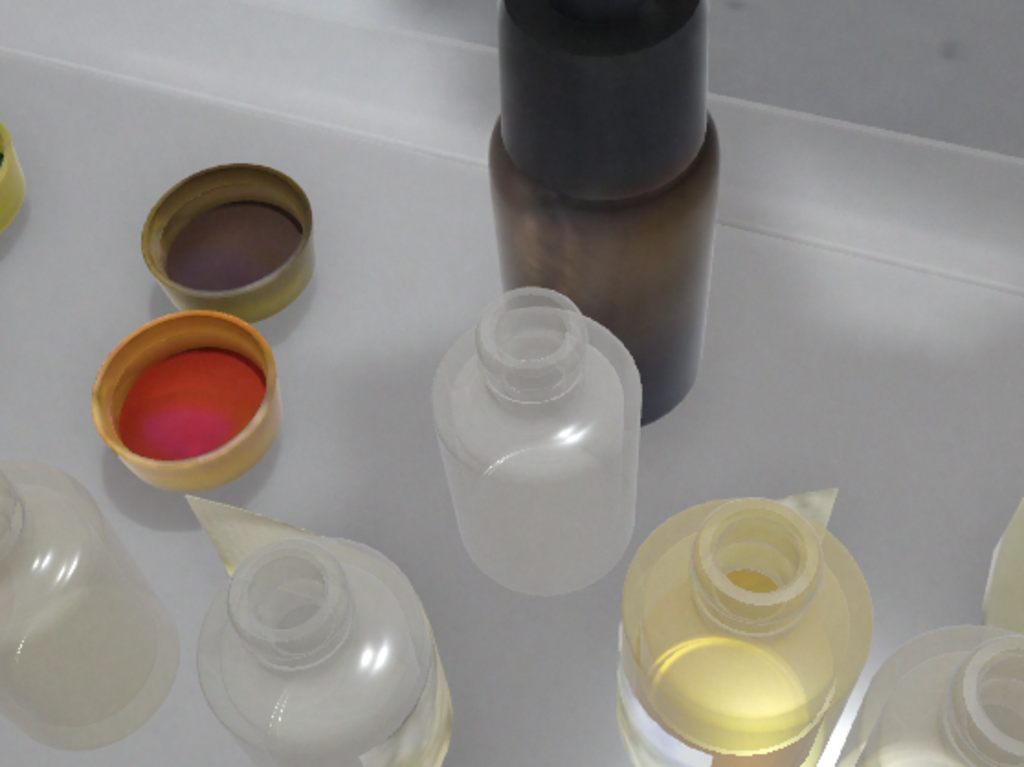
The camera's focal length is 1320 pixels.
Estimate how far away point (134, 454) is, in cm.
18.4
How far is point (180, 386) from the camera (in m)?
0.198
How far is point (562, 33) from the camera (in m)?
0.136
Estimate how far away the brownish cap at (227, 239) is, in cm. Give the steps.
Real span ≈ 2.7 cm
Endpoints: (144, 223), (315, 256)
Span in the image = sqrt((315 - 144)^2 + (256 - 223)^2) = 174 px
Depth = focal length * real span / span in the image = 1320 * 2.7 / 174 = 20.5 cm
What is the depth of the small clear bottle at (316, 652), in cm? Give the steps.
Real span ≈ 2.6 cm
Endpoints: (196, 661), (436, 645)
Span in the image = sqrt((436 - 196)^2 + (661 - 645)^2) = 241 px
Depth = focal length * real span / span in the image = 1320 * 2.6 / 241 = 14.2 cm
